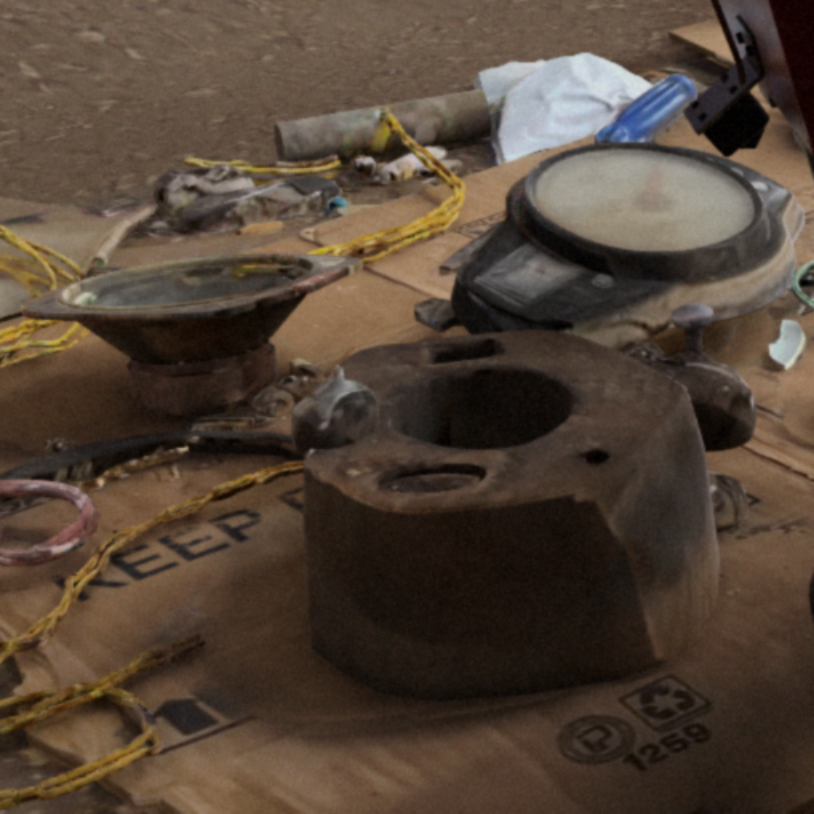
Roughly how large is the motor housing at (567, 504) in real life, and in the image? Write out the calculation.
Actual size: about 14.6 cm
Endpoints: (303, 540), (710, 485)
Size in the image = sqrt((710 - 303)^2 + (540 - 485)^2) = 411 px
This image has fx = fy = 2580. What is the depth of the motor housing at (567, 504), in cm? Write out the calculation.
Distance from the camera = focal length * actual size / size in the image = 2580 * 14.6 / 411 = 91.6 cm
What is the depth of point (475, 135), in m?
1.477
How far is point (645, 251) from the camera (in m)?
1.112
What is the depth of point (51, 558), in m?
0.990
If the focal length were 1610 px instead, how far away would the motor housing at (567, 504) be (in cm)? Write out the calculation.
Distance from the camera = focal length * actual size / size in the image = 1610 * 14.6 / 411 = 57.2 cm
